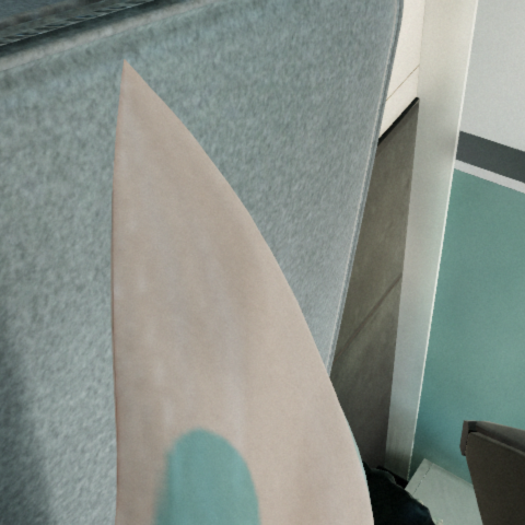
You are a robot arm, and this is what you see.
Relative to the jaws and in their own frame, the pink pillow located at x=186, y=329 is 0.2 cm to the right, 1.3 cm up and 0.6 cm forward.
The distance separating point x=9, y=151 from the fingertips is 18.2 cm.
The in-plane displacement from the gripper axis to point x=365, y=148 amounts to 11.9 cm to the right and 7.3 cm down.
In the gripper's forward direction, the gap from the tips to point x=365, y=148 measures 41.1 cm.
